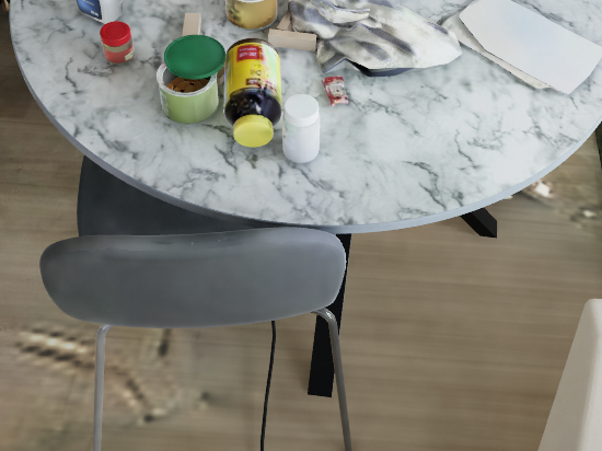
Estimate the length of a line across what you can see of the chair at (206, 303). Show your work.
True size ≈ 39.5 cm
Opposite edges: (53, 303), (332, 303)
Size in the image = 332 − 53 = 279 px
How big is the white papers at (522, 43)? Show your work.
True size ≈ 25.6 cm
Opposite edges: (455, 8), (587, 77)
Size in the image = √((587 − 455)² + (77 − 8)²) = 149 px
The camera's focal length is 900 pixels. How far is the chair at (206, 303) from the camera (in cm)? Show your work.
Distance = focal length × true size / size in the image = 900 × 39.5 / 279 = 127.4 cm
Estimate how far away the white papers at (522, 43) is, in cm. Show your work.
Distance = focal length × true size / size in the image = 900 × 25.6 / 149 = 154.6 cm
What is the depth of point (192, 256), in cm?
111.5
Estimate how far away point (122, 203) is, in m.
1.552
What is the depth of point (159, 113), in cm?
132.0
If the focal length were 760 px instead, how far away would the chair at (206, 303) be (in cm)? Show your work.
Distance = focal length × true size / size in the image = 760 × 39.5 / 279 = 107.6 cm
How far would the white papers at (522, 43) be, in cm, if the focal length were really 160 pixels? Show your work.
Distance = focal length × true size / size in the image = 160 × 25.6 / 149 = 27.5 cm
